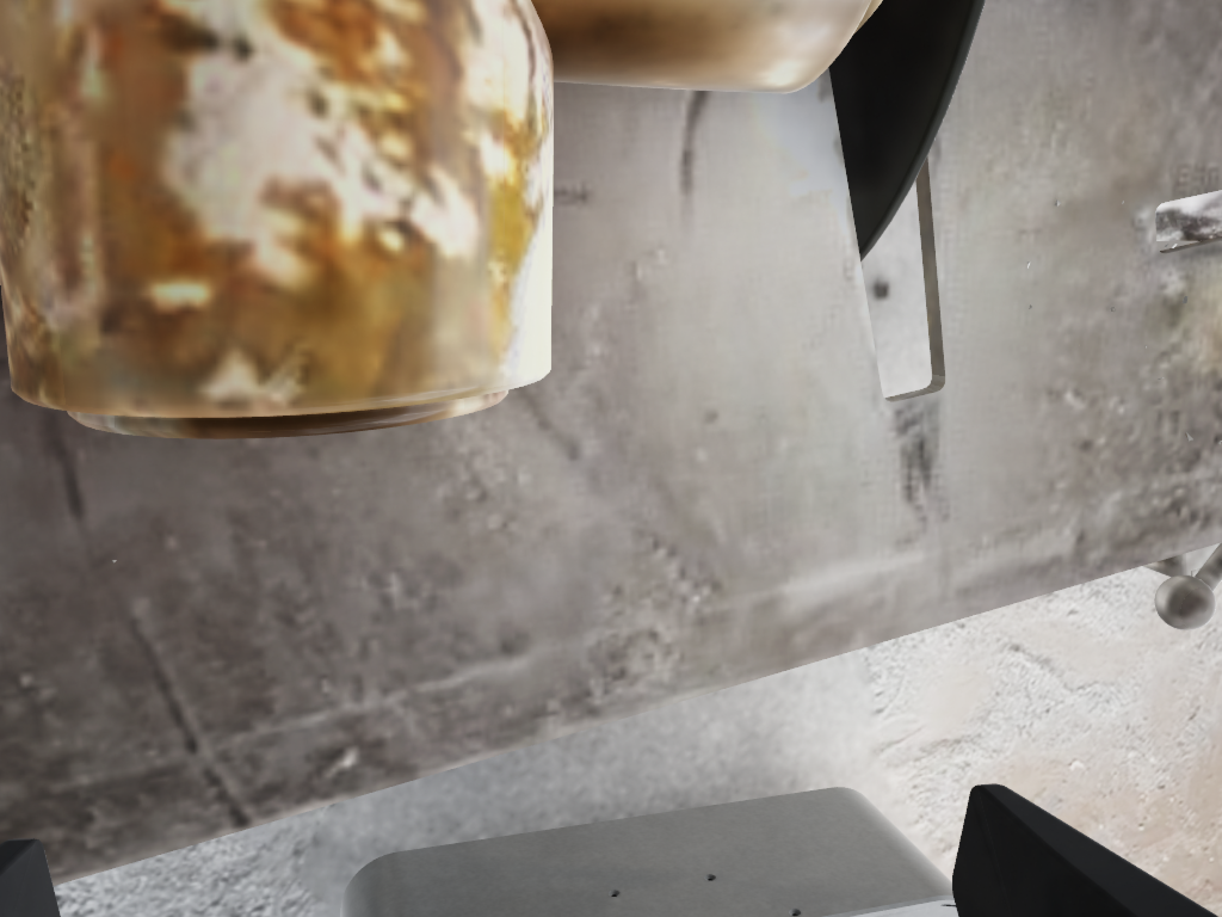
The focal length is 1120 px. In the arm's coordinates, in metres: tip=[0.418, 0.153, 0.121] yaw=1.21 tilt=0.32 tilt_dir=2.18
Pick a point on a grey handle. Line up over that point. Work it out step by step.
Grey handle: at (1185, 604)
Spot straight below the gripper: (409, 536)
Error right in the image ~ 0.321 m
Error up in the image ~ -0.082 m
Image right, in the arm's axes = (cos(yaw), sin(yaw)) = (cos(1.21), sin(1.21)) = (0.353, 0.936)
Image up, in the arm's axes = (-sin(yaw), cos(yaw)) = (-0.936, 0.353)
Move = error right * image right + error up * image up = 0.321 * (0.353, 0.936) + (-0.082) * (-0.936, 0.353) = (0.190, 0.272) m
Goal = tip + move = (0.418, 0.153) + (0.190, 0.272) = (0.608, 0.425) m
Distance to move = sqrt(0.190**2 + 0.272**2) = 0.332 m
Lined up before moving (within 0.02 m)? 0.332 >= 0.02, so no
